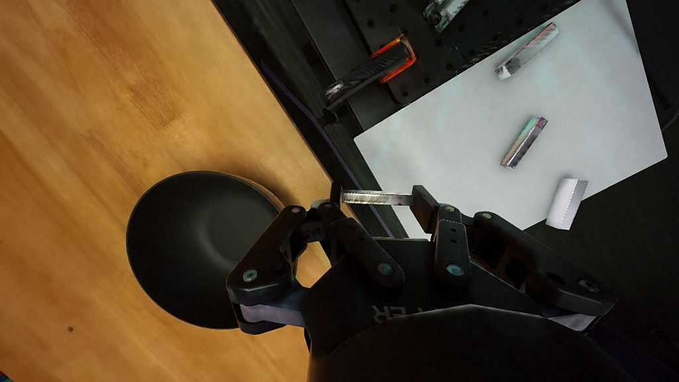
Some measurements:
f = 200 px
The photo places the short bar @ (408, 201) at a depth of 16.2 cm.
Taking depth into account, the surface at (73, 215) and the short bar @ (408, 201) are 41.6 cm apart.
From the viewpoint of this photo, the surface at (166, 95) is 23.5 cm away.
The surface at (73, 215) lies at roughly 26.5 cm from the camera.
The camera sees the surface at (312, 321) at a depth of 6.4 cm.
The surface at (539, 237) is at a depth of 103.7 cm.
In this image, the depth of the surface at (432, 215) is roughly 13.2 cm.
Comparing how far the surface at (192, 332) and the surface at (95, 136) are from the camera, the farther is the surface at (192, 332).
